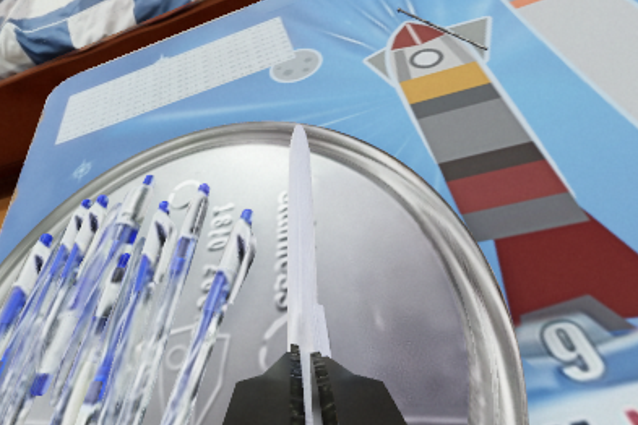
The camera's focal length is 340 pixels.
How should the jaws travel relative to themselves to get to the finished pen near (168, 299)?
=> left by 6 cm, up by 1 cm and forward by 5 cm
